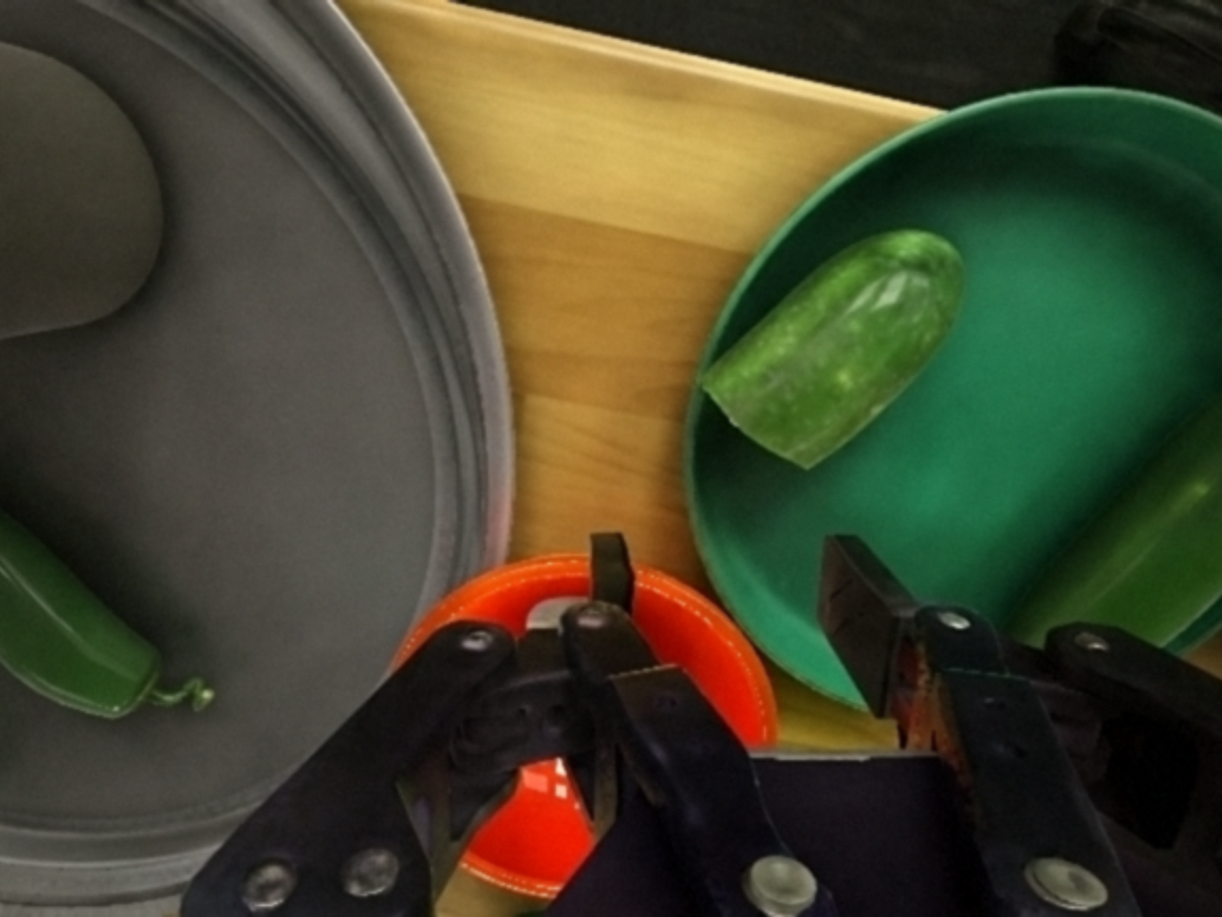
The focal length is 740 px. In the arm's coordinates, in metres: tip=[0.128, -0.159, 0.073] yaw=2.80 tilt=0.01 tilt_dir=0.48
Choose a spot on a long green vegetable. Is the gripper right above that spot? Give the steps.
Long green vegetable: at (1133, 584)
Spot straight below the gripper: (691, 493)
Offset right in the picture ≈ 0.124 m
Offset up in the picture ≈ -0.023 m
Picture right, in the arm's axes = (cos(yaw), sin(yaw)) = (cos(2.80), sin(2.80)) = (-0.942, 0.335)
Picture up, in the arm's axes = (-sin(yaw), cos(yaw)) = (-0.335, -0.942)
Move = offset right * picture right + offset up * picture up = 0.124 * (-0.942, 0.335) + (-0.023) * (-0.335, -0.942) = (-0.109, 0.063) m
Goal = tip + move = (0.128, -0.159) + (-0.109, 0.063) = (0.019, -0.096) m
Distance to move = sqrt((-0.109)^2 + 0.063^2) = 0.126 m
Lined up (within 0.02 m)? 0.126 >= 0.02, so no
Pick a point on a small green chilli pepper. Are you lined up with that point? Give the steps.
Small green chilli pepper: at (75, 667)
Spot straight below the gripper: (691, 493)
Offset right in the picture ≈ -0.187 m
Offset up in the picture ≈ -0.055 m
Picture right, in the arm's axes = (cos(yaw), sin(yaw)) = (cos(2.80), sin(2.80)) = (-0.942, 0.335)
Picture up, in the arm's axes = (-sin(yaw), cos(yaw)) = (-0.335, -0.942)
Move = offset right * picture right + offset up * picture up = -0.187 * (-0.942, 0.335) + (-0.055) * (-0.335, -0.942) = (0.195, -0.011) m
Goal = tip + move = (0.128, -0.159) + (0.195, -0.011) = (0.323, -0.170) m
Distance to move = sqrt(0.195^2 + (-0.011)^2) = 0.195 m
Lined up (within 0.02 m)? 0.195 >= 0.02, so no
